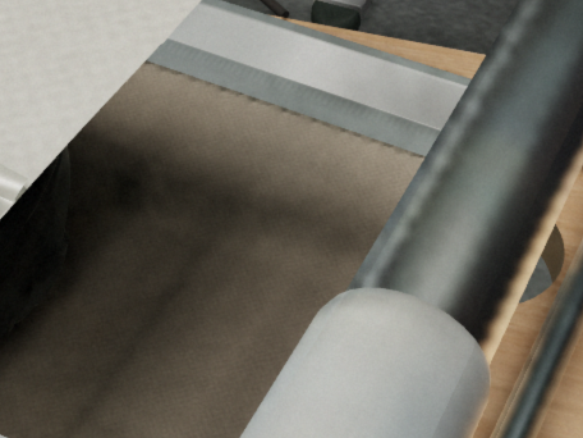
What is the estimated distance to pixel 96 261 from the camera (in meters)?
0.316

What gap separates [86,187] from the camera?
33.6 cm

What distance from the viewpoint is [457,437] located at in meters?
0.062

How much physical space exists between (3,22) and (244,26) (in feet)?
0.960

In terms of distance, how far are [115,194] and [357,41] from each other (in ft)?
0.356

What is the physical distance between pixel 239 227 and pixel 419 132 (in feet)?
0.218

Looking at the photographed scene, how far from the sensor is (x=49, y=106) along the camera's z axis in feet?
0.278

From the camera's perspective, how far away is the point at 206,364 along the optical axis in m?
0.294

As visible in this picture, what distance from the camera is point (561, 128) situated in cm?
7.8

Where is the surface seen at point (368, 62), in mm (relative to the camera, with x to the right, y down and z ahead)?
(24, -50, 368)

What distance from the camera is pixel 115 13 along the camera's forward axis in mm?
93

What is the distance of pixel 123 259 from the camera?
317mm

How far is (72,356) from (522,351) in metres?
0.118

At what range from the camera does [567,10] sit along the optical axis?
8.5cm

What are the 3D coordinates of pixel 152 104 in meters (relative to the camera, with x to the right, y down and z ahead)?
(-0.044, -0.036, 0.361)

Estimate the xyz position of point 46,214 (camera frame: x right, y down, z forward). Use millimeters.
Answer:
(-65, -1, 296)
